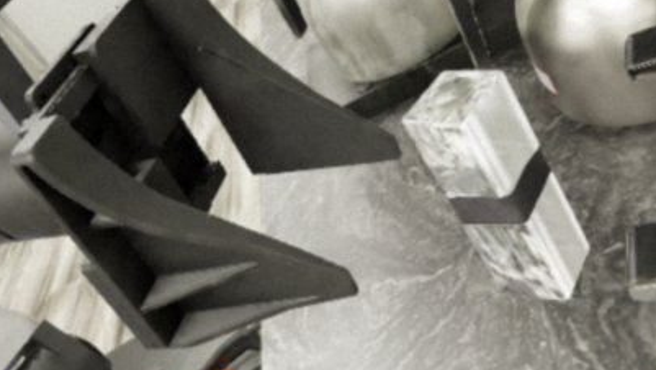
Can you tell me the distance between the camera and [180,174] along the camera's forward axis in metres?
0.38

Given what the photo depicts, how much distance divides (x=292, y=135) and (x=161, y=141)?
2.30 inches

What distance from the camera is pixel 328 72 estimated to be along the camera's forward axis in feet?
3.00

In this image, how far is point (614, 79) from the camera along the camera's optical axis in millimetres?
570

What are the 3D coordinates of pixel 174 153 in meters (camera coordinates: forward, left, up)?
(0.377, 0.070, 0.014)

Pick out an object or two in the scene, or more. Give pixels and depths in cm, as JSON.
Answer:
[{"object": "silver coffee carafe", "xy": [378, 10], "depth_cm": 77.7}, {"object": "clear rectangular block", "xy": [530, 218], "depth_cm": 47.7}]

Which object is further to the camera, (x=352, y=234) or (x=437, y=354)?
(x=352, y=234)

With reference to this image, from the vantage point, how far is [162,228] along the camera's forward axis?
11.14 inches

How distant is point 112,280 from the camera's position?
296 millimetres

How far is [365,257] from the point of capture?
652 millimetres

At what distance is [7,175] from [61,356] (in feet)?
0.96

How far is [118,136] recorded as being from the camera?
338mm

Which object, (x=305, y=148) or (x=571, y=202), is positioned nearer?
(x=305, y=148)

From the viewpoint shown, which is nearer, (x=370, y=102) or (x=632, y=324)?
(x=632, y=324)

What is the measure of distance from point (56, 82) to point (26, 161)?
0.06 metres

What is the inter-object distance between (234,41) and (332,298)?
0.12 m

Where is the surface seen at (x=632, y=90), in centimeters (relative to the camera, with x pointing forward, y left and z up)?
(57.2, -21.2, 6.5)

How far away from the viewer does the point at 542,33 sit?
0.59 m
